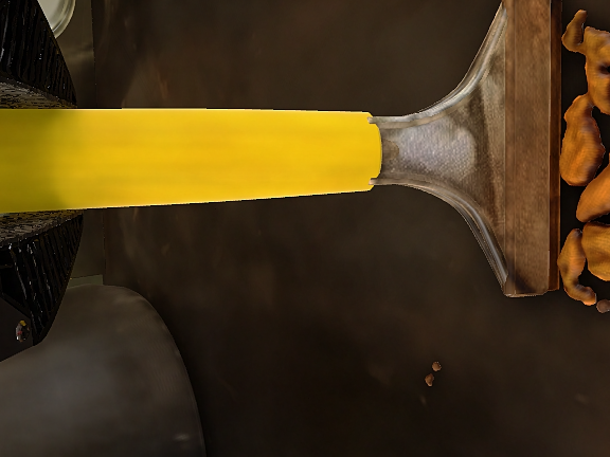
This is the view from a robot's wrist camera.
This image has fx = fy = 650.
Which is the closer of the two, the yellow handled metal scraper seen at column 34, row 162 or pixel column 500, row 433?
The yellow handled metal scraper seen at column 34, row 162 is nearer the lens.

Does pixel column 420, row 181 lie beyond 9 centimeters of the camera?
yep

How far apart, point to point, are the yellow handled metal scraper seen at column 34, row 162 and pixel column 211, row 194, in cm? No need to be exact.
Roughly 5 centimeters.

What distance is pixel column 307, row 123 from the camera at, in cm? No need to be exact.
18 centimeters.

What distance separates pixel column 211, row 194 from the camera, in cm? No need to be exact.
About 18 centimeters.

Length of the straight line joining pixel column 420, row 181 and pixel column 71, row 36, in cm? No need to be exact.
Close to 42 centimeters.

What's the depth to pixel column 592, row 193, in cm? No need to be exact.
I'd estimate 20 centimeters.

